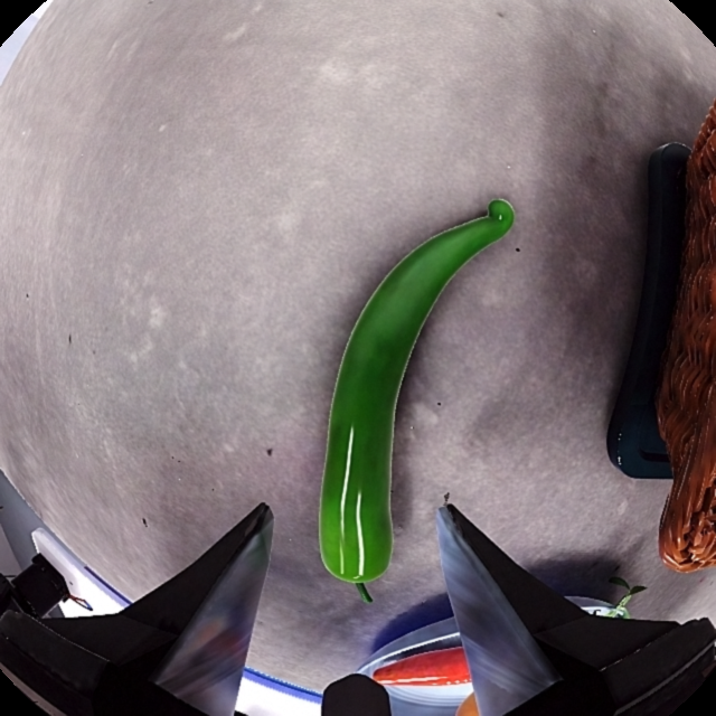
Could you estimate how far the spot at (x=229, y=378) is from the camera? (Unit: inches) -> 5.1 inches.
What distance separates the spot at (x=445, y=506) from the green chili pepper seen at (x=371, y=408)? (Unit: inches) -> 1.5 inches.
camera to the green chili pepper seen at (x=371, y=408) distance pls
(Unit: inches) -> 3.8 inches.
What's the camera's distance to the spot at (x=445, y=506)? (Unit: inches) -> 3.6 inches.
Quick check: how far is the spot at (x=82, y=364) from the spot at (x=267, y=225)? (Unit: inches) -> 5.6 inches.
